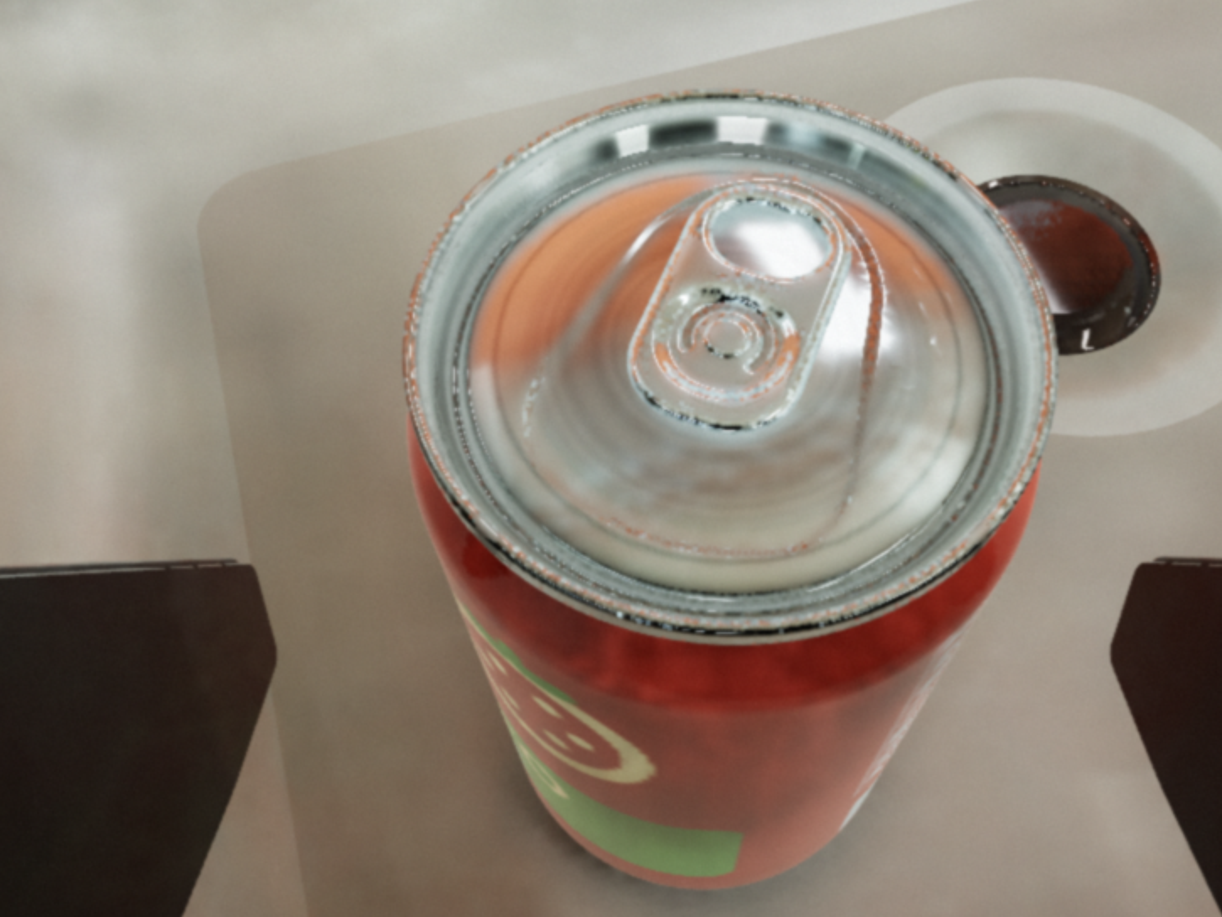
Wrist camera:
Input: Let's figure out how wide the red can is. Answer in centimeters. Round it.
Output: Around 5 cm, I'd say.
